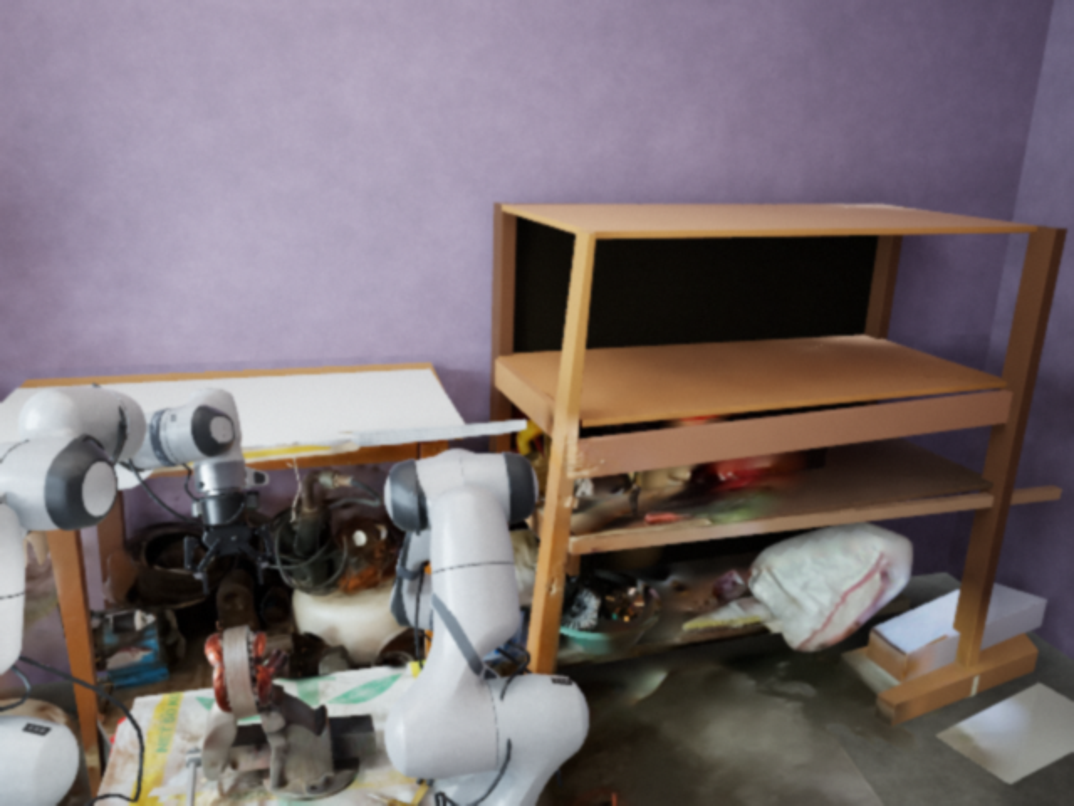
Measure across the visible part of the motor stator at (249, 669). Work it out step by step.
Real size ≈ 14.6 cm
Edge pixels: (241, 626), (258, 714)
Apparent size = √((258 − 241)² + (714 − 626)²) = 90 px
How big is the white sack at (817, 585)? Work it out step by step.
Real size ≈ 40.7 cm
Edge pixels: (775, 614), (895, 532)
Apparent size = √((895 − 775)² + (614 − 532)²) = 145 px
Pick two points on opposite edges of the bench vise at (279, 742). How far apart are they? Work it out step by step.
Real size ≈ 28.9 cm
Edge pixels: (201, 746), (375, 738)
Apparent size = √((375 − 201)² + (746 − 738)²) = 174 px
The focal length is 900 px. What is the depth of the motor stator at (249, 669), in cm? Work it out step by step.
Distance from the camera = focal length × real size / apparent size = 900 × 14.6 / 90 = 146.0 cm
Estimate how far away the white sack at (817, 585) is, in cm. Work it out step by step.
Distance from the camera = focal length × real size / apparent size = 900 × 40.7 / 145 = 252.6 cm
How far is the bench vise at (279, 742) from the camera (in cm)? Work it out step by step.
Distance from the camera = focal length × real size / apparent size = 900 × 28.9 / 174 = 149.5 cm
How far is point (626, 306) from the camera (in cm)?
242.6
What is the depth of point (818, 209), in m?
2.40
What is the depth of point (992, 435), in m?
2.30
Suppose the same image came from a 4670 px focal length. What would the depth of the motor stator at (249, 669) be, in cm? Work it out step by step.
Distance from the camera = focal length × real size / apparent size = 4670 × 14.6 / 90 = 757.6 cm
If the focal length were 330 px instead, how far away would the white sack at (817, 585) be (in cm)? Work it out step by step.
Distance from the camera = focal length × real size / apparent size = 330 × 40.7 / 145 = 92.6 cm
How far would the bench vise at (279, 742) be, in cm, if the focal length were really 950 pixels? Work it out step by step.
Distance from the camera = focal length × real size / apparent size = 950 × 28.9 / 174 = 157.8 cm
